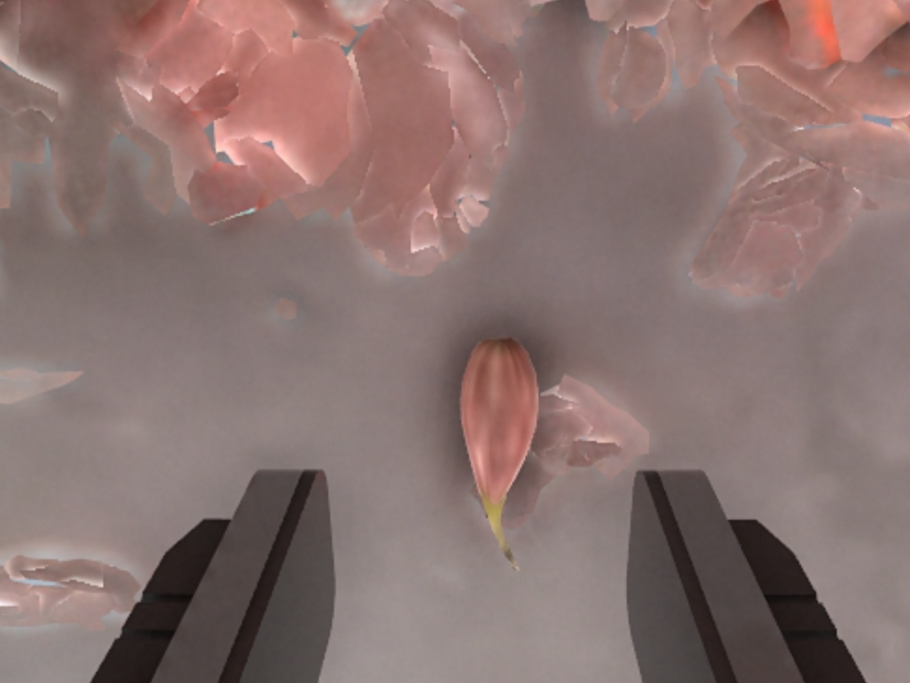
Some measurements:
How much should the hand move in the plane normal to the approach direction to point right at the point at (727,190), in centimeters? 3.6 cm to the right, 3.1 cm up
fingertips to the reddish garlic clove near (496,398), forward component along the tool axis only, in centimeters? 3.1 cm
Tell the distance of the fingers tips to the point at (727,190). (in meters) 0.063 m
